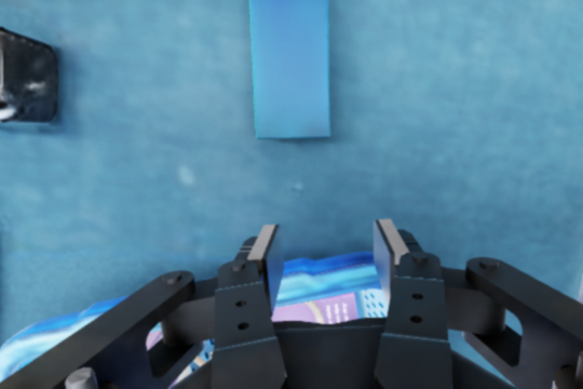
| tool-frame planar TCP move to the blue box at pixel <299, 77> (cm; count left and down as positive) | [1.8, -7.3] |
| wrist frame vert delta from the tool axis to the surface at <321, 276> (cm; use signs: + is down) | 3.7 |
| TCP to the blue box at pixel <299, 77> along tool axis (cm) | 12.4 |
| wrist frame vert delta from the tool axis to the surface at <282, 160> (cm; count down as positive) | -0.9 |
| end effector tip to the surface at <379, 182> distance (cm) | 16.3 |
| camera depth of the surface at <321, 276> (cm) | 21.0 |
